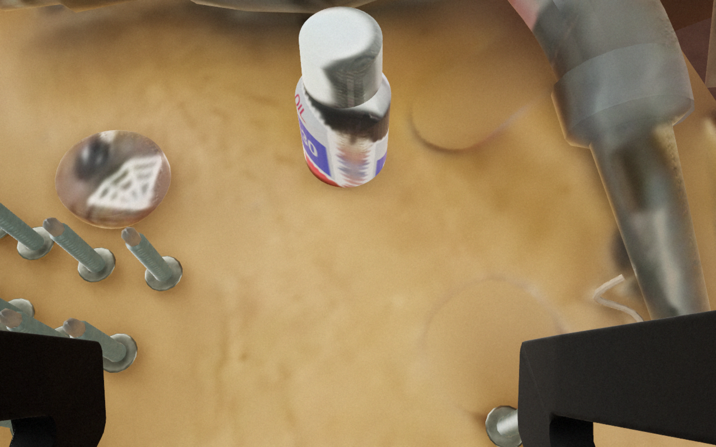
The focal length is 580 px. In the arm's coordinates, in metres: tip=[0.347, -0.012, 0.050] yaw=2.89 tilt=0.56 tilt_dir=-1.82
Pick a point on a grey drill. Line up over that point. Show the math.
Grey drill: at (610, 109)
Where the gripper would land: (337, 443)
Gap right in the picture ≈ 0.097 m
Gap up in the picture ≈ 0.109 m
Picture right, in the arm's axes = (cos(yaw), sin(yaw)) = (cos(2.89), sin(2.89)) = (-0.969, 0.249)
Picture up, in the arm's axes = (-sin(yaw), cos(yaw)) = (-0.249, -0.969)
Move = gap right · picture right + gap up · picture up = 0.097 · (-0.969, 0.249) + 0.109 · (-0.249, -0.969) = (-0.121, -0.081) m
New position = tip + move = (0.347, -0.012) + (-0.121, -0.081) = (0.226, -0.093) m
Length of the move = √((-0.121)² + (-0.081)²) = 0.146 m
Already lined up (within 0.02 m)? 0.146 ≥ 0.02, so no
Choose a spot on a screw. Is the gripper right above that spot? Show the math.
Screw: at (96, 269)
Where the gripper would land: (337, 443)
Gap right in the picture ≈ -0.088 m
Gap up in the picture ≈ 0.059 m
Picture right, in the arm's axes = (cos(yaw), sin(yaw)) = (cos(2.89), sin(2.89)) = (-0.969, 0.249)
Picture up, in the arm's axes = (-sin(yaw), cos(yaw)) = (-0.249, -0.969)
Move = gap right · picture right + gap up · picture up = -0.088 · (-0.969, 0.249) + 0.059 · (-0.249, -0.969) = (0.071, -0.079) m
New position = tip + move = (0.347, -0.012) + (0.071, -0.079) = (0.418, -0.091) m
Length of the move = √(0.071² + (-0.079)²) = 0.106 m
Lined up (within 0.02 m)? 0.106 ≥ 0.02, so no
